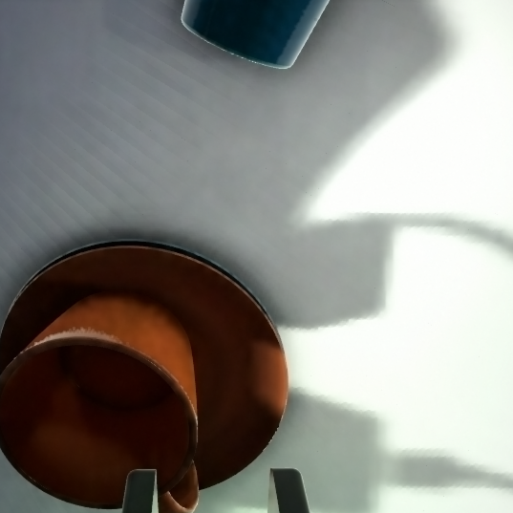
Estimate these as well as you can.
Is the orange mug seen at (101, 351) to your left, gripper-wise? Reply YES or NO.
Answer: YES.
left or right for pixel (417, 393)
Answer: Right.
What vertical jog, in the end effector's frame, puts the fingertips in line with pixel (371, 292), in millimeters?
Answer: Up 20 mm.
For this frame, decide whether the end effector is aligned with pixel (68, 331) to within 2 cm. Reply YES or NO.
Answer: NO.
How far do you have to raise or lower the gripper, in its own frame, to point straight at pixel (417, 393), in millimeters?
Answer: Down 17 mm.
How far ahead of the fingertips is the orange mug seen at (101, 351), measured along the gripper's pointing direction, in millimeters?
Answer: About 70 mm.
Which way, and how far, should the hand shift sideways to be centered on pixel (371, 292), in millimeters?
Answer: Right 52 mm.
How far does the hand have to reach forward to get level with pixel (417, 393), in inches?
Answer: About 2.8 in.
